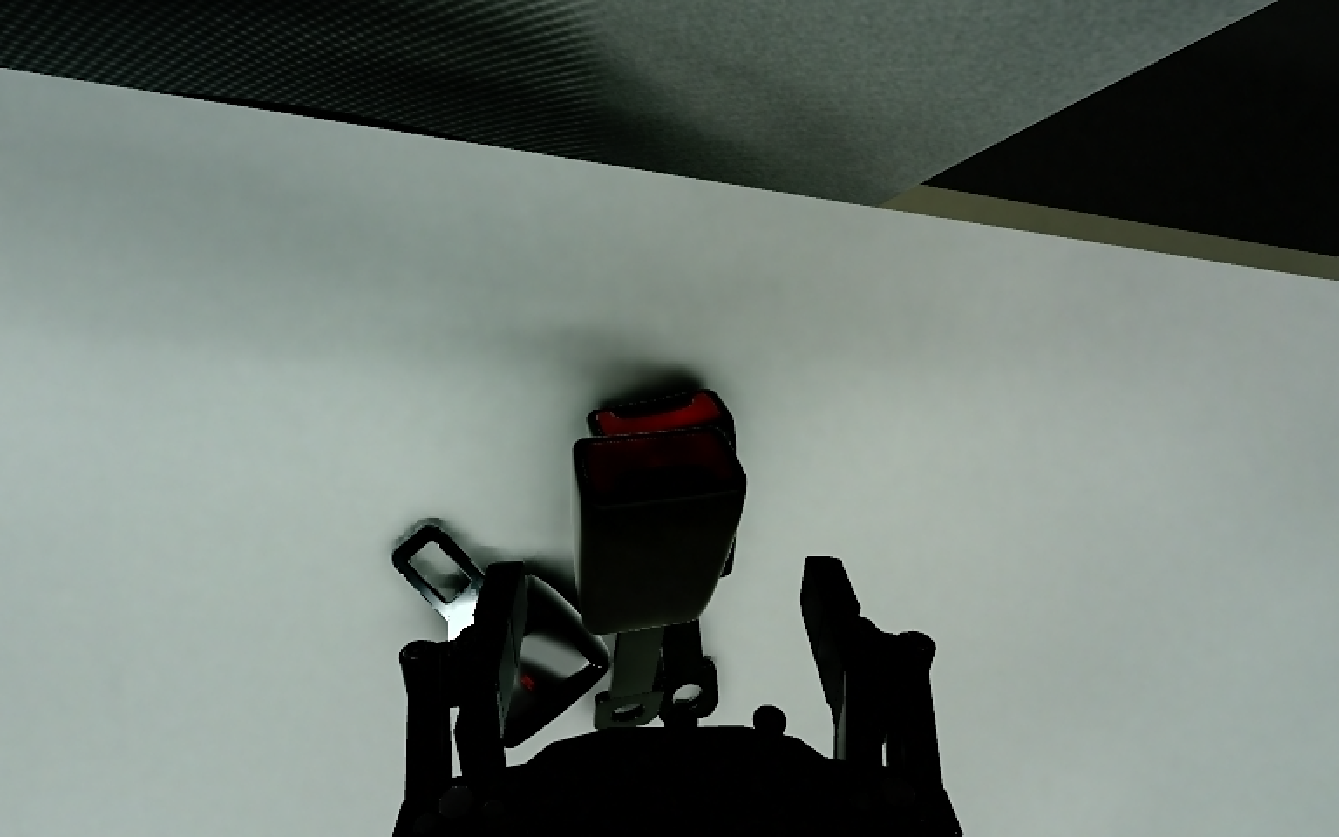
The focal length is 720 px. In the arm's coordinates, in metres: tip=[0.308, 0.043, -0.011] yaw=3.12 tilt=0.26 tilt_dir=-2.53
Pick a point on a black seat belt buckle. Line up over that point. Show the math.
Black seat belt buckle: at (651, 569)
Going straight down, the gripper lands at: (641, 527)
Offset right in the picture ≈ 0.004 m
Offset up in the picture ≈ -0.020 m
Picture right, in the arm's axes = (cos(yaw), sin(yaw)) = (cos(3.12), sin(3.12)) = (-1.000, 0.022)
Picture up, in the arm's axes = (-sin(yaw), cos(yaw)) = (-0.022, -1.000)
Move = offset right · picture right + offset up · picture up = 0.004 · (-1.000, 0.022) + (-0.020) · (-0.022, -1.000) = (-0.004, 0.020) m
New position = tip + move = (0.308, 0.043) + (-0.004, 0.020) = (0.304, 0.063) m
Length of the move = √((-0.004)² + 0.020²) = 0.02040 m
Lined up before the move (within 0.02 m)? 0.02040 ≥ 0.02, so no
